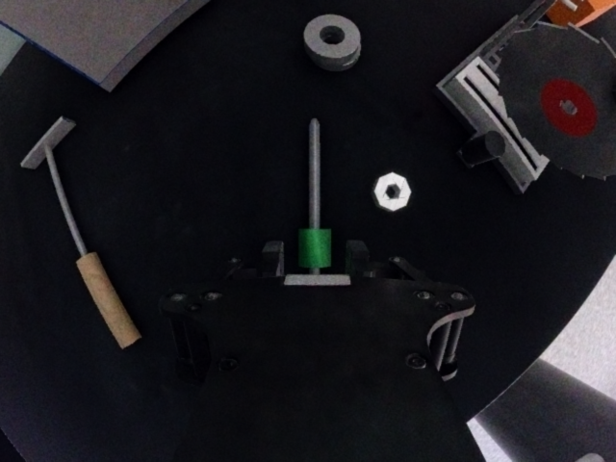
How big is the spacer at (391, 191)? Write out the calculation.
Physical size ~ 2.4 cm
Edges: (373, 199), (408, 184)
Size in pixels = sqrt((408 - 373)**2 + (199 - 184)**2) = 38 px
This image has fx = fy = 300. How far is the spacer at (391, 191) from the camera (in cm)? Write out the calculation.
Depth = focal length * physical size / size in pixels = 300 * 2.4 / 38 = 18.9 cm
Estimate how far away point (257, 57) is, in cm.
18.3
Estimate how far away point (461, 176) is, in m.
0.186
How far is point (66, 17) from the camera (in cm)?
9.1
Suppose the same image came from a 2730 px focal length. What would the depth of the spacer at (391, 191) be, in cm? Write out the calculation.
Depth = focal length * physical size / size in pixels = 2730 * 2.4 / 38 = 172.4 cm
